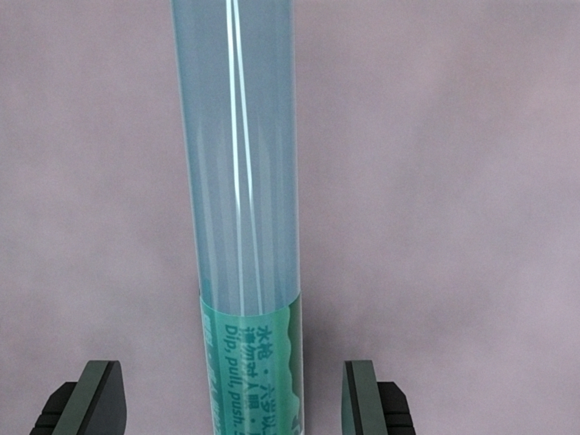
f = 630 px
**How far does the clear toy tube sit from the gripper fingertips? Report lengths in inches. Leave out the unit.**
1.7

**How far across, left or right, is the spot at pixel column 226, row 376 from the jaws? Report lengths in inches. Leave out the unit. Count right as positive.**
-0.1

**How far forward of the tool tip is the spot at pixel column 226, row 376, along the tool axis? Report lengths in inches. Leave out the unit.**
0.4

**Distance from the jaw tips to the spot at pixel column 548, row 2 along the approach axis? Report lengths in inches. Leave out the unit.**
1.0

**Should the TCP slide left or right to align with the spot at pixel column 550, row 199?**
right

